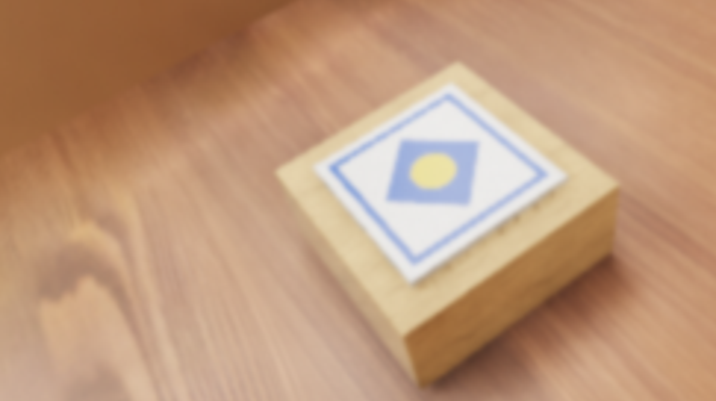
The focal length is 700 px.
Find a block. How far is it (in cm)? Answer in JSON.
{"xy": [587, 210], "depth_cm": 42.2}
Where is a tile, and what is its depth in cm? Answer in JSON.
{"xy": [467, 172], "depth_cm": 44.8}
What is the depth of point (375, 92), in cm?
63.4
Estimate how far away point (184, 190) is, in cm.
59.9
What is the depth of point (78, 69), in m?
0.671
